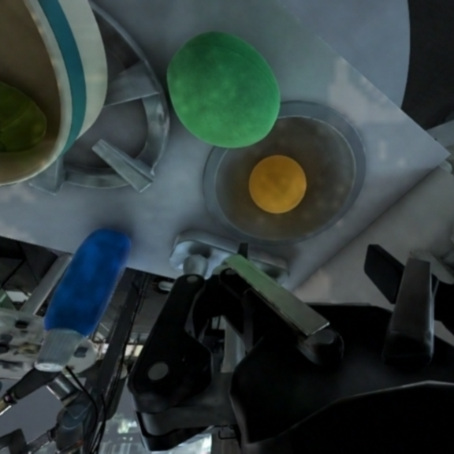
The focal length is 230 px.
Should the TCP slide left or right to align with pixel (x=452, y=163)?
Right
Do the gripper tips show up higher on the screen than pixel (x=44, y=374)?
Yes
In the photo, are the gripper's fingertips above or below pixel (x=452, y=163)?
Below
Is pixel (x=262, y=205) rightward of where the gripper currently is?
No
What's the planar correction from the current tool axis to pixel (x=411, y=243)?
11.9 centimeters right / 2.1 centimeters down
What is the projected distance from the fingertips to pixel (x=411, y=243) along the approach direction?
About 5.9 centimeters
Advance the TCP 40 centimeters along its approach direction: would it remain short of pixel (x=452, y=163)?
No
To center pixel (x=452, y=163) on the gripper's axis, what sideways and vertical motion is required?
23.3 centimeters right / 4.8 centimeters up
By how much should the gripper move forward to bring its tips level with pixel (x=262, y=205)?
About 9.0 centimeters
